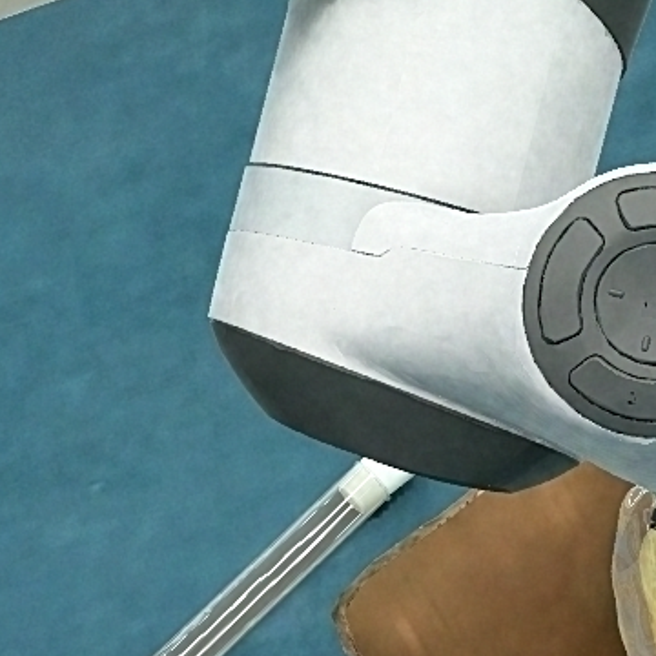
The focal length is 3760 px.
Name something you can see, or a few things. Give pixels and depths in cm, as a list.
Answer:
- clear tube [181, 655]: 142.9 cm

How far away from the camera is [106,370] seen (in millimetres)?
1545

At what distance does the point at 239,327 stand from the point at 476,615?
286mm

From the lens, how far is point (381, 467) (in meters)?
1.454

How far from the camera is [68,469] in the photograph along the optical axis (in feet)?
4.991

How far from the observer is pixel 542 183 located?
103.1 cm

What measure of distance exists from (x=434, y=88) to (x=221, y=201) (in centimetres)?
56.6

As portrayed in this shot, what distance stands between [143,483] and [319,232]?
497mm

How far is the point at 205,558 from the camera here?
1.476m

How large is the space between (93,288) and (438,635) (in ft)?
1.119

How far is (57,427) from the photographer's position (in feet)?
5.038

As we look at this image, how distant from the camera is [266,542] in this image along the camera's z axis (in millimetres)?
1472

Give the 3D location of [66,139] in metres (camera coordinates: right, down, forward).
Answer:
(-0.113, -0.081, 1.627)

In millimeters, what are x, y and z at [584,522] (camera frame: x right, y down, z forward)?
(89, 67, 1305)

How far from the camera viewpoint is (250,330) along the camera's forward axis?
1032 mm
